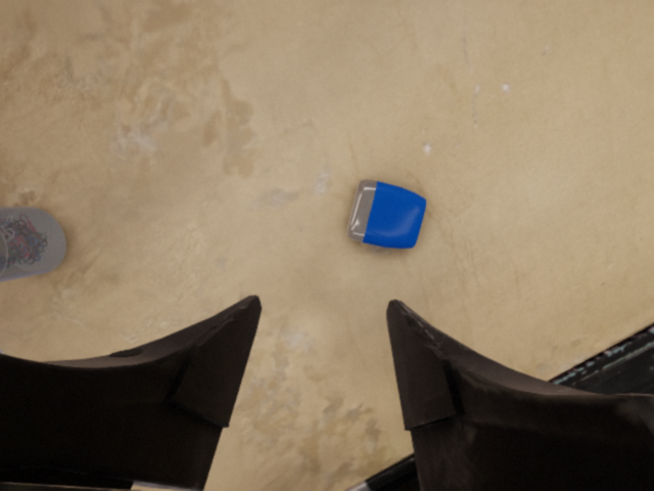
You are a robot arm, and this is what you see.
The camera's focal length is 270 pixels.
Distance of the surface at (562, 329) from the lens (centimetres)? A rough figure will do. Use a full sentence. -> The z-distance from the camera to the surface at (562, 329) is 23 centimeters.
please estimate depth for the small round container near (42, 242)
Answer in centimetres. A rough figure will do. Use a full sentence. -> The camera's distance to the small round container near (42, 242) comes out to 21 centimeters.
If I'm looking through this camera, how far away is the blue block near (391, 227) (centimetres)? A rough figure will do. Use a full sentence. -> The distance from the camera to the blue block near (391, 227) is 20 centimeters.
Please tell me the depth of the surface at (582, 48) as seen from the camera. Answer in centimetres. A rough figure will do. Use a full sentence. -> The depth of the surface at (582, 48) is 20 centimeters.
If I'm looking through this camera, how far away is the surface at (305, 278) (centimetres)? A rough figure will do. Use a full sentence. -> From where the picture was taken, the surface at (305, 278) is about 23 centimeters away.
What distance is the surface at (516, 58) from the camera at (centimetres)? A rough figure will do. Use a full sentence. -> The surface at (516, 58) lies at roughly 20 centimeters from the camera.
